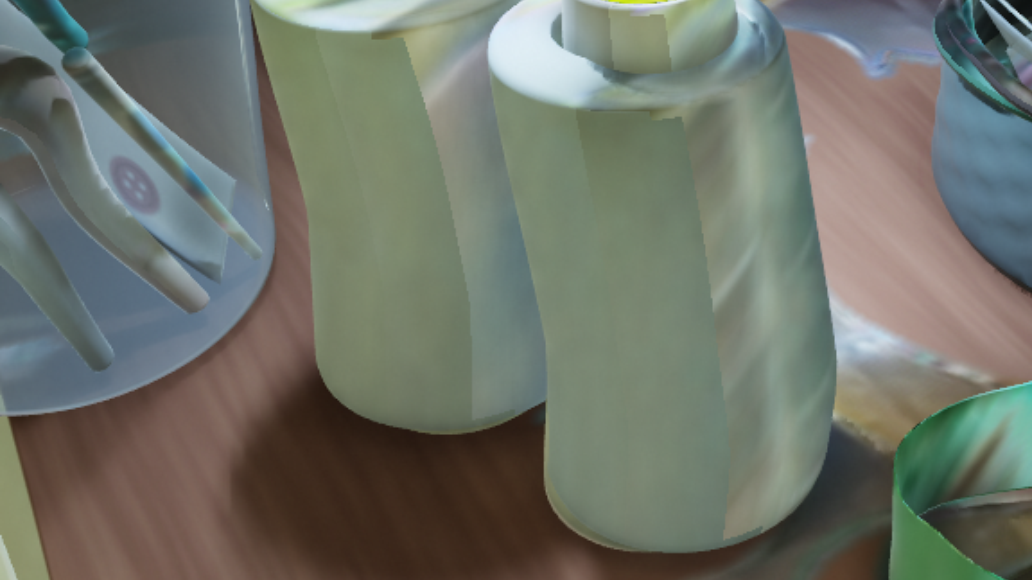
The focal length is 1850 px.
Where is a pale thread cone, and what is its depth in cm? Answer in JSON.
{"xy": [691, 178], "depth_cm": 30.5}
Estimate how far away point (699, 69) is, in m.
0.303
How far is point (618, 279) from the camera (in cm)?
31.6
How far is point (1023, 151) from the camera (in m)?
0.396
